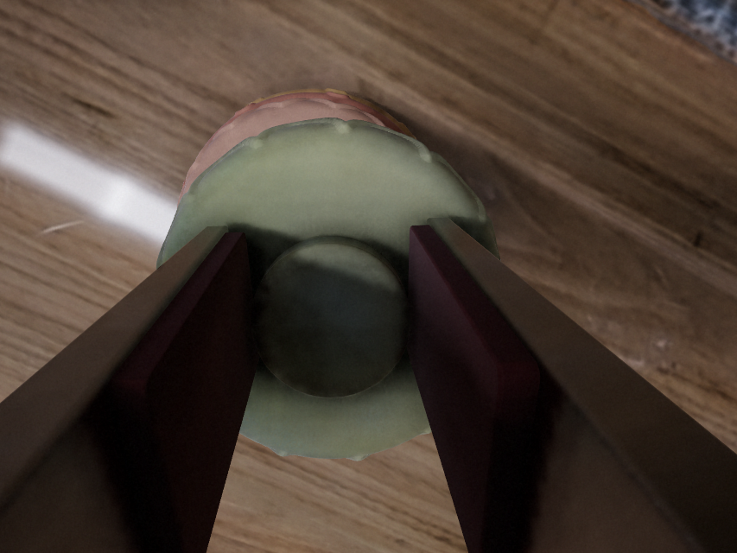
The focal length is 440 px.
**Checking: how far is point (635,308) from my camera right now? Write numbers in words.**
Nineteen centimetres

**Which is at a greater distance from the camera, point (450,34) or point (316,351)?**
Point (450,34)

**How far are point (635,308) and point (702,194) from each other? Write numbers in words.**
Five centimetres

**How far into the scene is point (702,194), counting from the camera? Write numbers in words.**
Eighteen centimetres

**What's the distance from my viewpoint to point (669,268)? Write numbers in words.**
Nineteen centimetres

